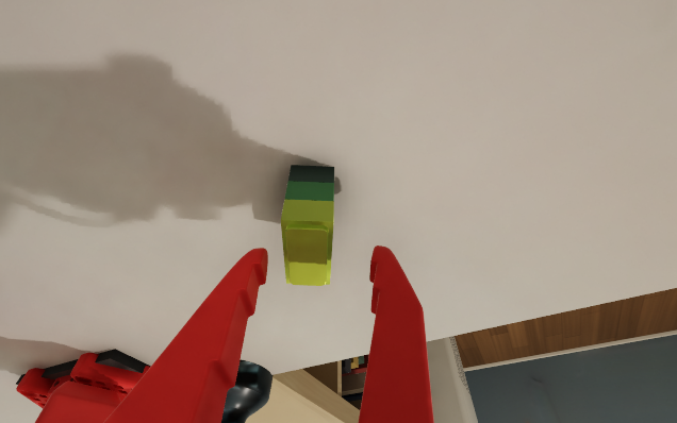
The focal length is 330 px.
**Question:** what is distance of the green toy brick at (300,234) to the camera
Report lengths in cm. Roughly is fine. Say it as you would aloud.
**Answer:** Ten centimetres

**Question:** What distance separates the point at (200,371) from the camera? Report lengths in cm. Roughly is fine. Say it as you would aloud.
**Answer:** Seven centimetres

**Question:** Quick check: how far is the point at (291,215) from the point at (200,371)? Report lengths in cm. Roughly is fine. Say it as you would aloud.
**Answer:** Five centimetres

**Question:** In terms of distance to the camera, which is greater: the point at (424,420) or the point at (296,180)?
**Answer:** The point at (296,180)

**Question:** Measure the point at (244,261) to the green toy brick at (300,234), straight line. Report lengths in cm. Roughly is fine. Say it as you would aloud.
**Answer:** Two centimetres

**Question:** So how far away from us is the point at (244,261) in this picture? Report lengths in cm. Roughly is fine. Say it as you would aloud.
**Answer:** Ten centimetres

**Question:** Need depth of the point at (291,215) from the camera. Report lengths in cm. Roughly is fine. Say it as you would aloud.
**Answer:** Ten centimetres

